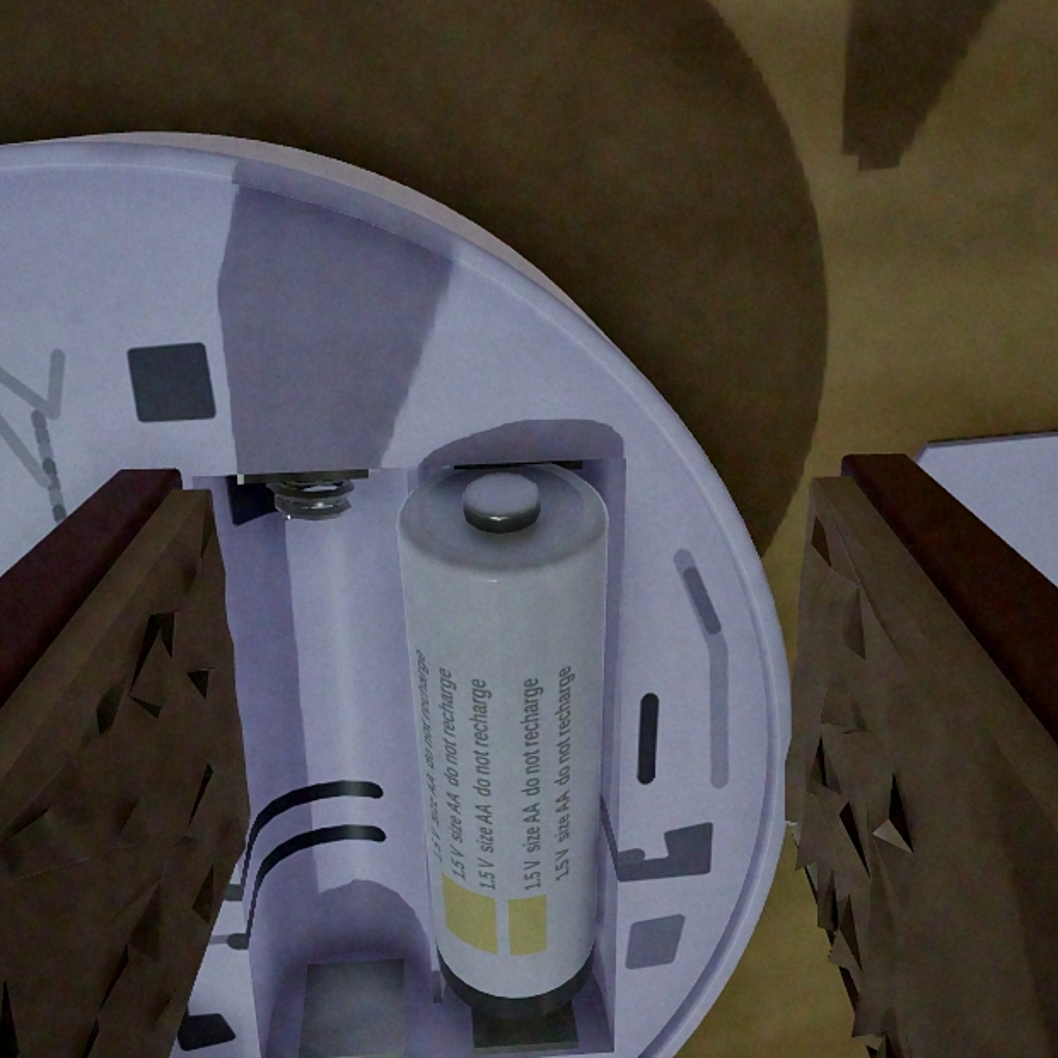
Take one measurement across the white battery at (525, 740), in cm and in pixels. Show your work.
True size ≈ 1.3 cm
Edges: (418, 744), (602, 738)
Size in the image = √((602 − 418)² + (744 − 738)²) = 184 px
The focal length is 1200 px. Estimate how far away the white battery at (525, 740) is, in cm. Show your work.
Depth = focal length × true size ÷ size in the image = 1200 × 1.3 ÷ 184 = 8.5 cm
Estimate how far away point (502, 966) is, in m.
0.097
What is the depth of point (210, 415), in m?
0.081
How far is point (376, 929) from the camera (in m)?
0.114
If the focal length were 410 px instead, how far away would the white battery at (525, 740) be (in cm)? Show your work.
Depth = focal length × true size ÷ size in the image = 410 × 1.3 ÷ 184 = 2.9 cm
